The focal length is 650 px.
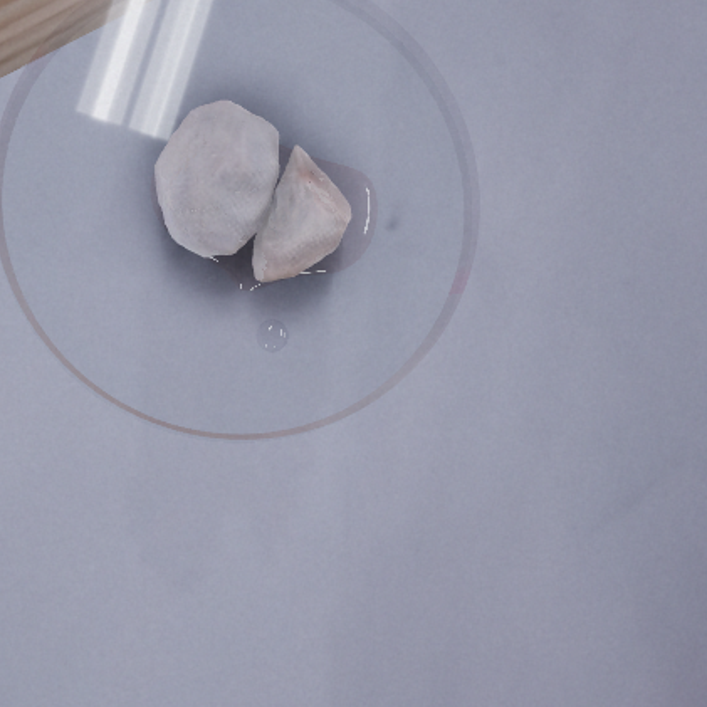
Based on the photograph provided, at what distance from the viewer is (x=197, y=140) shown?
0.357ft

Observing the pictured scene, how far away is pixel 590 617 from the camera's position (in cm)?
14.6

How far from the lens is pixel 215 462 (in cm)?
12.5

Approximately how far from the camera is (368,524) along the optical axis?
0.438 feet

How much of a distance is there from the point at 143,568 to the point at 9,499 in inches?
1.09

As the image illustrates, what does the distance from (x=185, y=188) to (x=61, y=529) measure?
0.07m

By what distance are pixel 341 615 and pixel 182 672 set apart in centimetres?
3.2

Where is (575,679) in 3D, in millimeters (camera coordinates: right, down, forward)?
(44, 66, 146)

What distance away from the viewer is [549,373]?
5.64 inches

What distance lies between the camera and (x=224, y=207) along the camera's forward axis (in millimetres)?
105

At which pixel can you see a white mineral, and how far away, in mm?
(224, 195), 104 mm

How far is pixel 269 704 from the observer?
0.13 meters

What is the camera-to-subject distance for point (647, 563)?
0.15m

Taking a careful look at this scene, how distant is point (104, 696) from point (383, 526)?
6.0cm

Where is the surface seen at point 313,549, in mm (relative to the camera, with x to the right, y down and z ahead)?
(-9, 38, 131)
